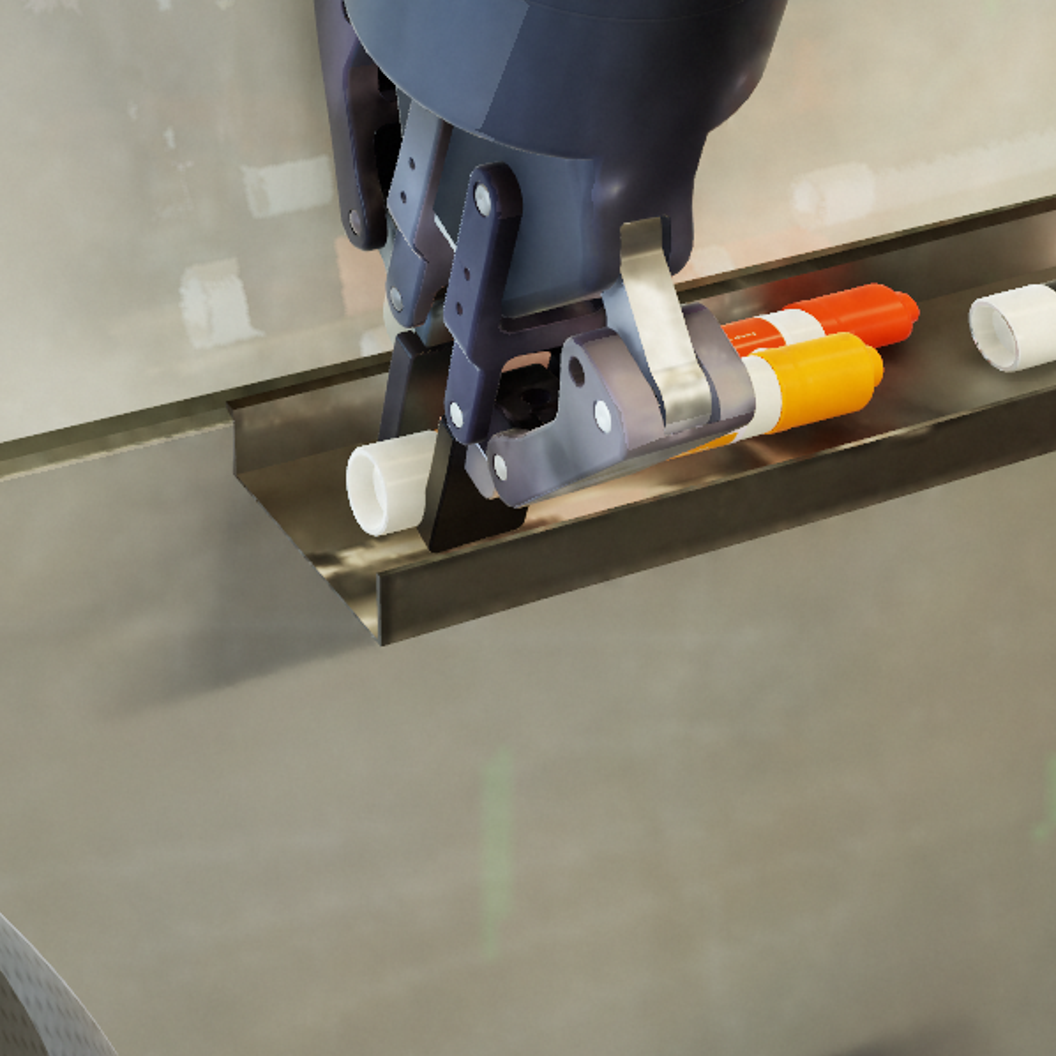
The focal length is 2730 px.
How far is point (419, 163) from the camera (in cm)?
49.7
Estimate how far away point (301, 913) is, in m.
0.653
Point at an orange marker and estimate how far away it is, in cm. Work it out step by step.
Location: (375, 484)
Endpoints: (387, 439), (408, 527)
Apparent size = √((408 - 387)² + (527 - 439)²) = 90 px
Real size ≈ 1.8 cm
Distance = focal length × real size / apparent size = 2730 × 1.8 / 90 = 54.6 cm
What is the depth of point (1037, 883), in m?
0.797
